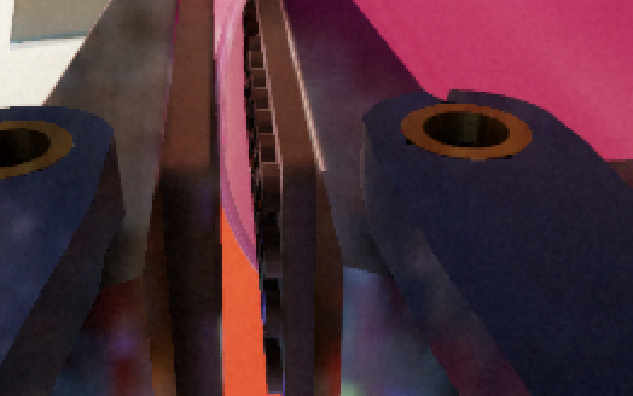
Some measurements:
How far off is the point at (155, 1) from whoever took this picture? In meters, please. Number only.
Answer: 0.074
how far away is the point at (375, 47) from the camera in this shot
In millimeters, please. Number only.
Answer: 63
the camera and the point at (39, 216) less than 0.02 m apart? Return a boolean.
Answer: False
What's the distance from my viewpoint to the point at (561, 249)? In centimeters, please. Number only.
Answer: 3.2
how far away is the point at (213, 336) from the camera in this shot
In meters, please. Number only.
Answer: 0.054
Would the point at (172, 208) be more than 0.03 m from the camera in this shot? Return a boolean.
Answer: True
